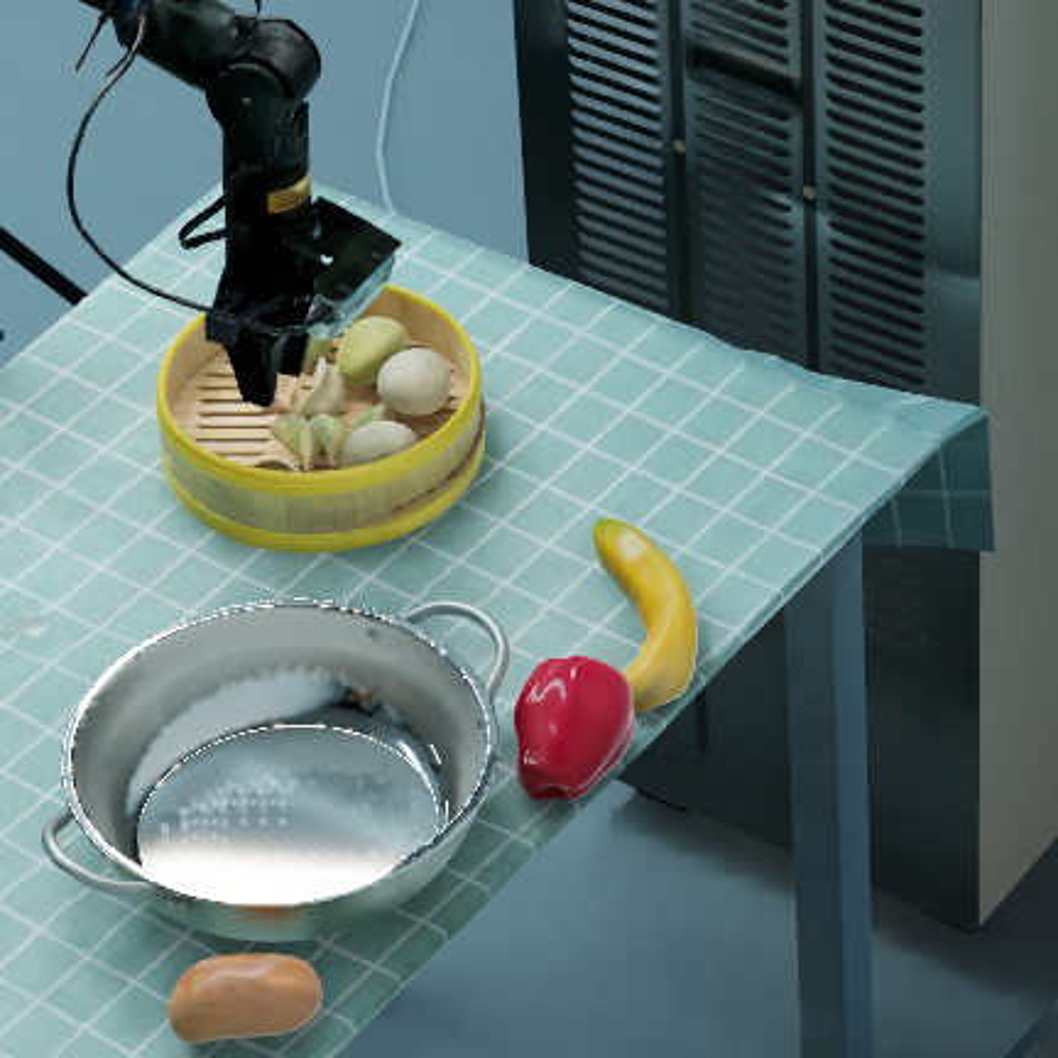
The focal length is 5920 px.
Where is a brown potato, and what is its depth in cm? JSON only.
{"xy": [295, 995], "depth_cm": 358.9}
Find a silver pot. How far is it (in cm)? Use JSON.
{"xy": [363, 757], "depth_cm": 380.7}
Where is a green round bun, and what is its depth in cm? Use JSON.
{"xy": [356, 353], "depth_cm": 402.4}
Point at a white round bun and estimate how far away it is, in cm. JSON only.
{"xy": [420, 371], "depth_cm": 399.5}
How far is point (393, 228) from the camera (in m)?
4.222
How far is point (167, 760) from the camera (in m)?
3.819
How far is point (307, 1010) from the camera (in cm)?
359.3
